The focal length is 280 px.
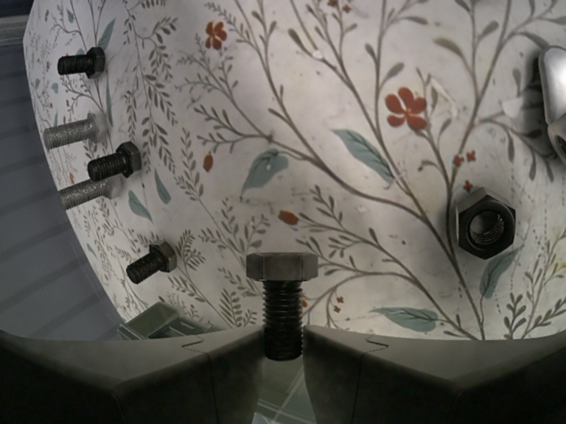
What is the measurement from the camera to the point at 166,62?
0.420 feet

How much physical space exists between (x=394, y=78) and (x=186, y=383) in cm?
10.1

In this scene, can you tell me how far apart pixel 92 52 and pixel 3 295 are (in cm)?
32.7

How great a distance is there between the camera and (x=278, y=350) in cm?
7.5

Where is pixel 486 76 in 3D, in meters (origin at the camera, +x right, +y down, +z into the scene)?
(0.067, -0.045, 0.068)

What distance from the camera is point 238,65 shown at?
0.110m

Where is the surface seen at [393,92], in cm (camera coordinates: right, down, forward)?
(3.9, -4.2, 8.6)

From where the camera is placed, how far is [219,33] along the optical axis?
10.8 cm

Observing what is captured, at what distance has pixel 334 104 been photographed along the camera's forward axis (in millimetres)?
98

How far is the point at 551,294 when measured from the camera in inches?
2.98

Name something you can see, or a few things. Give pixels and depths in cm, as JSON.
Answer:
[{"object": "silver screw", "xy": [74, 132], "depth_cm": 15.4}, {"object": "black nut", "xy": [472, 202], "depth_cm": 7.7}, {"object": "black screw", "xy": [283, 308], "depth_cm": 7.8}]

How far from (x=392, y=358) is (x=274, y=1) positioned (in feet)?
0.399

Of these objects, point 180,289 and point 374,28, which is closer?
point 374,28

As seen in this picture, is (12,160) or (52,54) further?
(12,160)

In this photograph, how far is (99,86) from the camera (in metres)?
0.167

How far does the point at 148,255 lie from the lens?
171 millimetres

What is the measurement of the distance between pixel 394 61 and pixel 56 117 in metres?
0.332

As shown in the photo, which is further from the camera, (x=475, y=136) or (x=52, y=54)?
(x=52, y=54)
